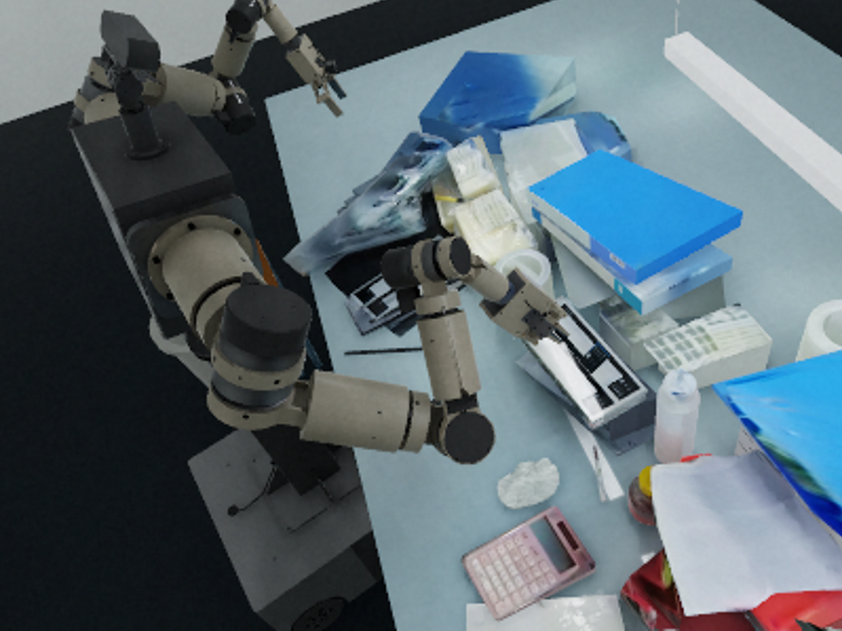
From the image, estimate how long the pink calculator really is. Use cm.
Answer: 17.5 cm
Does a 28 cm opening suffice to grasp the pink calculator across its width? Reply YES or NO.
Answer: YES
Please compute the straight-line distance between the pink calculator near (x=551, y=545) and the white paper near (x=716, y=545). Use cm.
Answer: 24.8 cm
